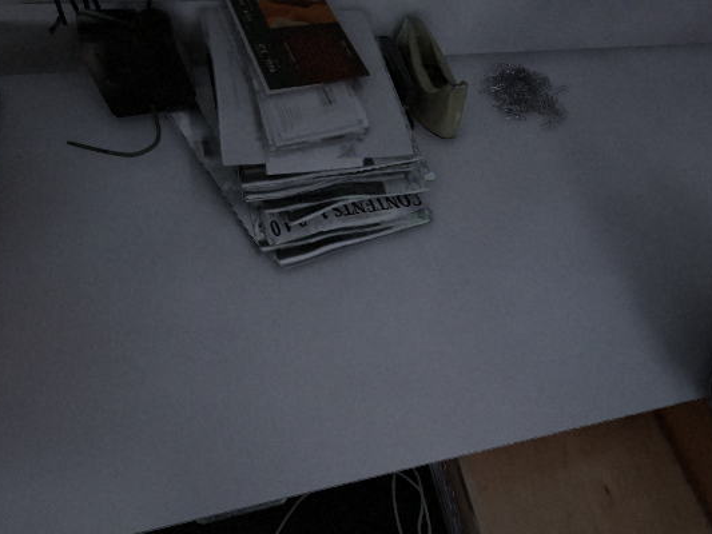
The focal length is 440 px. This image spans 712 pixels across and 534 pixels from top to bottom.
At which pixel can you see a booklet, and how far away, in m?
(315,39), 0.545 m

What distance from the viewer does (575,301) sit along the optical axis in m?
0.54

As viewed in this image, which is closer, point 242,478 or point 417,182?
point 242,478

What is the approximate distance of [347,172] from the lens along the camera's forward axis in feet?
1.61

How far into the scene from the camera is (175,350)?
17.58 inches

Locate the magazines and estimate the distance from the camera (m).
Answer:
(257,176), 0.463 m

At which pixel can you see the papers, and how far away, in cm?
(309,106), 49.4 cm

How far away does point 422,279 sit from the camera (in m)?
0.53

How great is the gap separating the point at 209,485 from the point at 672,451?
62.8 cm

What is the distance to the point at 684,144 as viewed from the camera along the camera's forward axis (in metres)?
0.71

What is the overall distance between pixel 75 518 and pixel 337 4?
67.3cm

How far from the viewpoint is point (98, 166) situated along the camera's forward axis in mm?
543

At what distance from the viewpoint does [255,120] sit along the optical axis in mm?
497

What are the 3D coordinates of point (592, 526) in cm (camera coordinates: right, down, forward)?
(30.1, 33.1, 56.9)

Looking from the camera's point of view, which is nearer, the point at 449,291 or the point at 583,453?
the point at 449,291

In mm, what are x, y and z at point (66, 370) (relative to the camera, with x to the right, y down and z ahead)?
(-284, 101, 423)

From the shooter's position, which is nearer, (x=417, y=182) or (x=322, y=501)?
(x=417, y=182)

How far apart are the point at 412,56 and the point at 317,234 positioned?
316mm

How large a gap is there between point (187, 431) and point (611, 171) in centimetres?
66.0

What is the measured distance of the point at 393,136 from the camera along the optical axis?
20.18 inches
